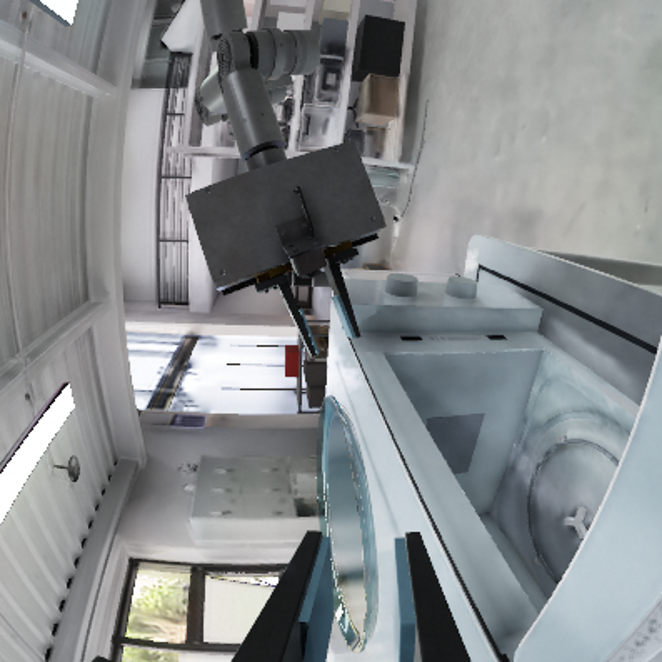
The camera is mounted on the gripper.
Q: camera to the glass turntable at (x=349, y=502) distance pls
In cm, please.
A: 32 cm
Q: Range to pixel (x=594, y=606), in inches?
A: 3 in
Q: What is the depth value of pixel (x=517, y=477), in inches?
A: 18 in
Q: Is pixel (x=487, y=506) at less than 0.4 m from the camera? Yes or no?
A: No
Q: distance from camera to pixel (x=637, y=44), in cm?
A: 82 cm
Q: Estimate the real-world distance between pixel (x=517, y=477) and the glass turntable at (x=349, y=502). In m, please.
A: 0.25 m
